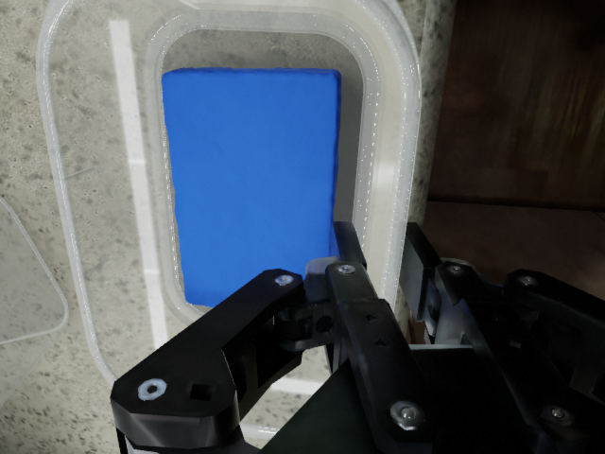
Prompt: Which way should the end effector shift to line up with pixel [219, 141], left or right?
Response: left

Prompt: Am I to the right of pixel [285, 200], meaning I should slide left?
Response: yes

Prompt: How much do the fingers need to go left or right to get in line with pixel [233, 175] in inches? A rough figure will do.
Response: 2 left

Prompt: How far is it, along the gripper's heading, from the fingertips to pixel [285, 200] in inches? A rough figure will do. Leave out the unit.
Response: 1

